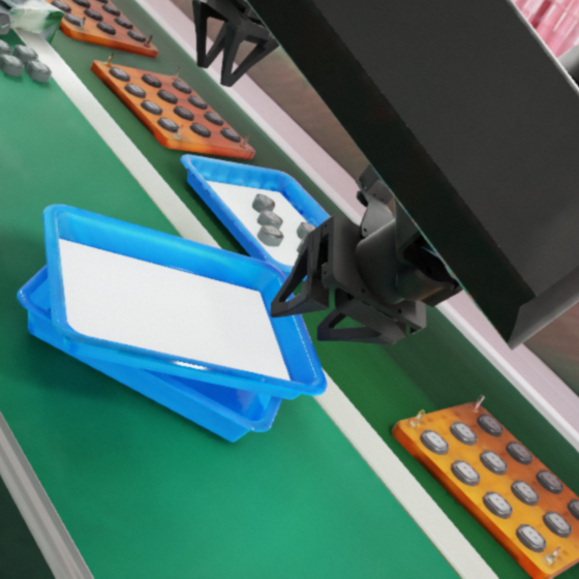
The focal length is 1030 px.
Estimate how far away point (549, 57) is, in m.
0.41
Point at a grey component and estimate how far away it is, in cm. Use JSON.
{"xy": [558, 525], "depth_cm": 91.1}
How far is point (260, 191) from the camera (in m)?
1.25
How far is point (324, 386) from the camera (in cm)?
80.1
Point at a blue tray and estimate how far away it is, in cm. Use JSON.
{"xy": [201, 264], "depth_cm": 88.6}
